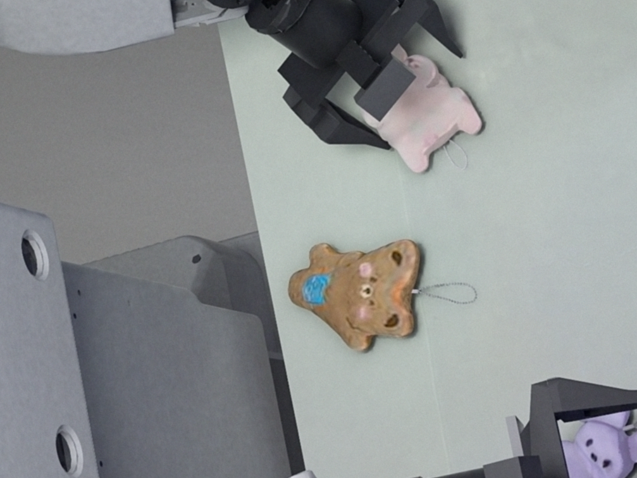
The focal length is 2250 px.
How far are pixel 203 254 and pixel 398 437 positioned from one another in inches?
20.89

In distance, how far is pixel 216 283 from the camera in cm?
221.9

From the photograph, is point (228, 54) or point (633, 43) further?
point (228, 54)

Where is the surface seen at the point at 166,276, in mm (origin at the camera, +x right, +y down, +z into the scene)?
(-151, 37, 2225)

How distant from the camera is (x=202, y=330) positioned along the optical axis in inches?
67.36

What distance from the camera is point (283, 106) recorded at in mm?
1809

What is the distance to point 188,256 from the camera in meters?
2.230

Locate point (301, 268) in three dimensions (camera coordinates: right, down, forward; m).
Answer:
(-0.014, 0.023, 1.787)

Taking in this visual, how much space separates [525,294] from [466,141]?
0.424 ft

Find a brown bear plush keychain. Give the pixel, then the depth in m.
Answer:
(358, 291), 1.722 m

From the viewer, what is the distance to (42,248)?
4.474ft

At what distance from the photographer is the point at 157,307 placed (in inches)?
64.74

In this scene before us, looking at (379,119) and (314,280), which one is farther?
(314,280)

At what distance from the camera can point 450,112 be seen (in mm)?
1726

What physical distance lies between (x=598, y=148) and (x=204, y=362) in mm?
340

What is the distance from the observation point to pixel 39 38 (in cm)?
159.4

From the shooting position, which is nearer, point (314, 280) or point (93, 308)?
point (93, 308)

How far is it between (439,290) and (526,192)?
0.101 meters
